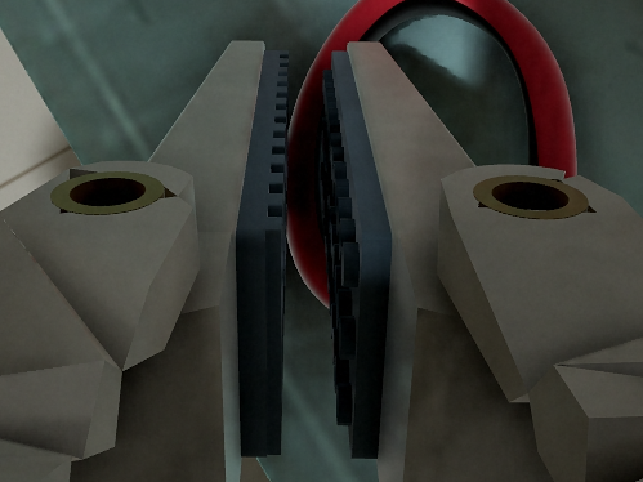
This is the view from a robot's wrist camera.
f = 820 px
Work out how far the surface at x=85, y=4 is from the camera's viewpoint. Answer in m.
Close to 0.125 metres.
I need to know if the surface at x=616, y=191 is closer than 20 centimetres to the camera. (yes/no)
Yes.
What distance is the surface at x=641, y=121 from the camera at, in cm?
Depth: 12.2 centimetres.
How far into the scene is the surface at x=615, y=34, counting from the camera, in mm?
About 126 millimetres.
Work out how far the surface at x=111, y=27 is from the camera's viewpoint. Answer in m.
Estimated at 0.124 metres.
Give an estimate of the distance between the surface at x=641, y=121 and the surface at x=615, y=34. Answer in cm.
It's about 1.5 centimetres.
